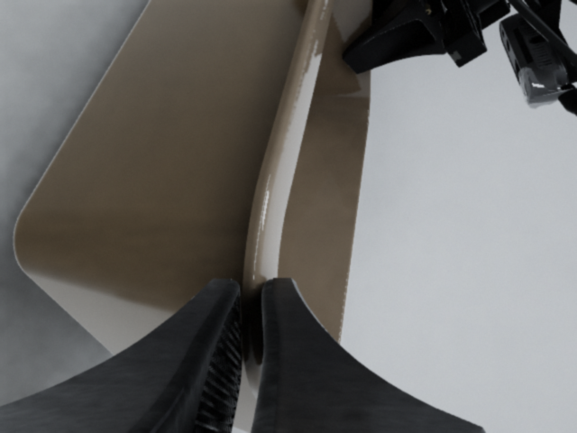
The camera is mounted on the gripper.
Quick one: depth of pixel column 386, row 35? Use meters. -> It's 0.358m away.
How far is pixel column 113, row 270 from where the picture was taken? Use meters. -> About 0.140m.
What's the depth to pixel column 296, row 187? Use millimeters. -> It's about 374mm away.
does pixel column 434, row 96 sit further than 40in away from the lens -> No
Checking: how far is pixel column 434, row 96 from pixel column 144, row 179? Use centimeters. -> Estimated: 48.5cm.
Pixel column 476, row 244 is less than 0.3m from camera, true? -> No
